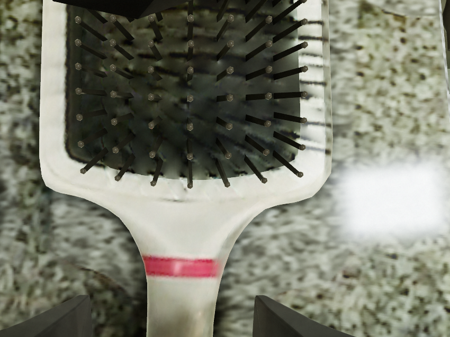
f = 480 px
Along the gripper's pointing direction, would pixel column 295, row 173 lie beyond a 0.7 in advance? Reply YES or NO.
NO.

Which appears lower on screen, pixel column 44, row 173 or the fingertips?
The fingertips are lower in the photo.

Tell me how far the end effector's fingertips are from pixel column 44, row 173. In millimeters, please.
Measured from the fingertips, pixel column 44, row 173 is 54 mm away.

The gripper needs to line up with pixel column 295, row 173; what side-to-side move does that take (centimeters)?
Seen from the wrist camera, pixel column 295, row 173 is offset from the fingertips by 3.2 cm to the right.

